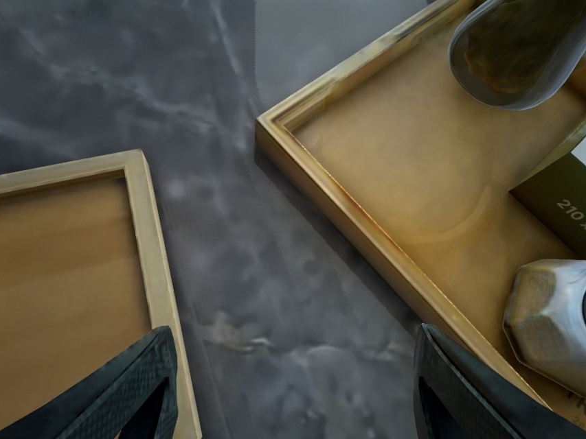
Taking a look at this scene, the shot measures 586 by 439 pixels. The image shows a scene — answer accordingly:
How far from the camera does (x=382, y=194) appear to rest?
0.707ft

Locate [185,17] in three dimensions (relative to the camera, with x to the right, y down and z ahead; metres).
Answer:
(-0.071, -0.133, 0.252)

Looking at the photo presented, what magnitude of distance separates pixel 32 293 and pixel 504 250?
24.0cm

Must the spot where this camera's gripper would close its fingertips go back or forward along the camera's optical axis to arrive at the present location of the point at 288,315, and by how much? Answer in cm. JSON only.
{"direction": "forward", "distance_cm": 9.6}

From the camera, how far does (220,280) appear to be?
0.639 feet

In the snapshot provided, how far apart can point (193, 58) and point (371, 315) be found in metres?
0.19

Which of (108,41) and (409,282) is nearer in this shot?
(409,282)

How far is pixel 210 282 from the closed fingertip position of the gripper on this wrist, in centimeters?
10.6

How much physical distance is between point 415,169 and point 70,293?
191 millimetres

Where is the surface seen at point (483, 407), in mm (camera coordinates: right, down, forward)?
(30, 30, 60)

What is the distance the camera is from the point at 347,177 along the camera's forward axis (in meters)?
0.22

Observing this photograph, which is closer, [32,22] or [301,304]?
[301,304]

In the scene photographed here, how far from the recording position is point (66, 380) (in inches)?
6.41

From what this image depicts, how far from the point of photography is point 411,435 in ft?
0.59

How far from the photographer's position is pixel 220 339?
0.18 meters

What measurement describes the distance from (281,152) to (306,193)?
2.6 cm

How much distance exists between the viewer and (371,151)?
0.737ft

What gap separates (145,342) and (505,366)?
15.9cm

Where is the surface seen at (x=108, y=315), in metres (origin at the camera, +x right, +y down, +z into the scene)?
(-0.083, 0.043, 0.173)

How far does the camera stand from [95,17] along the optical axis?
0.24 metres

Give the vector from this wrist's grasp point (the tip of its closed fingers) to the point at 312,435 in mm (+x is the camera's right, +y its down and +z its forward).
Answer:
(9, 67, 78)

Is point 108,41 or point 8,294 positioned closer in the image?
point 8,294

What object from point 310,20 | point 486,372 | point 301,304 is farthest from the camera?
point 310,20

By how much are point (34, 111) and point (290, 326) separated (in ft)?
0.61

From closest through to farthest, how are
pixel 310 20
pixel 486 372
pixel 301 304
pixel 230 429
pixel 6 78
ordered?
pixel 486 372
pixel 230 429
pixel 301 304
pixel 6 78
pixel 310 20

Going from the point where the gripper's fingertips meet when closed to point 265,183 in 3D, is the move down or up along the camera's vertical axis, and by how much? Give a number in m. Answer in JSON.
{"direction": "up", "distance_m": 0.053}

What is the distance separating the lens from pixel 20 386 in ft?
0.53
